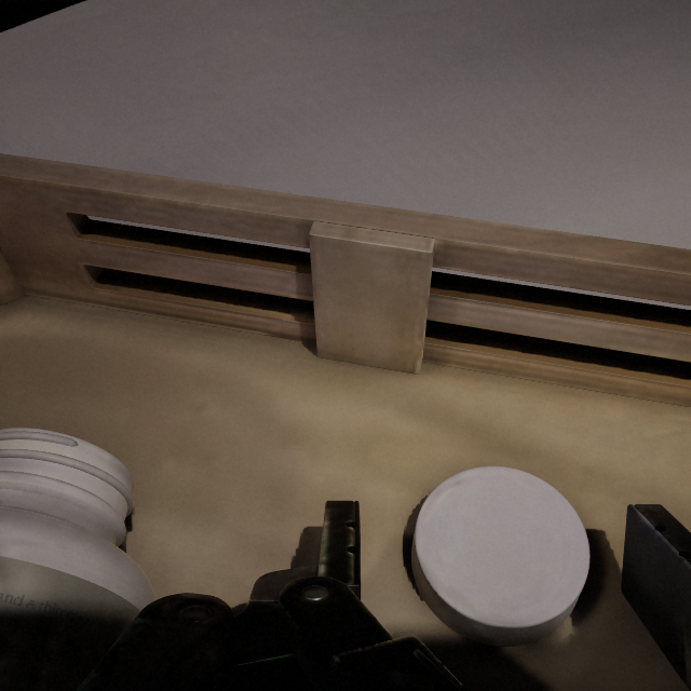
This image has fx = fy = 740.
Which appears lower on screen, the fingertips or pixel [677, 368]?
the fingertips
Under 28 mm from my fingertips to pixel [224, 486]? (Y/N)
N
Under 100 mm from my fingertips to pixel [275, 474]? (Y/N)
Y
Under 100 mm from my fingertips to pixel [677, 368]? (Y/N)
Y
